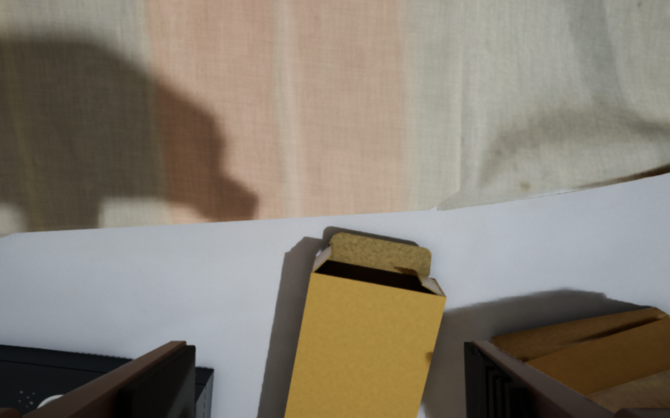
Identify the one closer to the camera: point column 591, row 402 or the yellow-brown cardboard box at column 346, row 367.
point column 591, row 402
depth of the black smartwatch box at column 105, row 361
35.5 centimeters
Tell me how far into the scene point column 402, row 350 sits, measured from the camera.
31.4 centimeters
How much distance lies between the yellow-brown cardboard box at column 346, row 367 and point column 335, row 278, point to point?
7.0 centimeters
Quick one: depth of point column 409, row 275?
34.4 centimeters
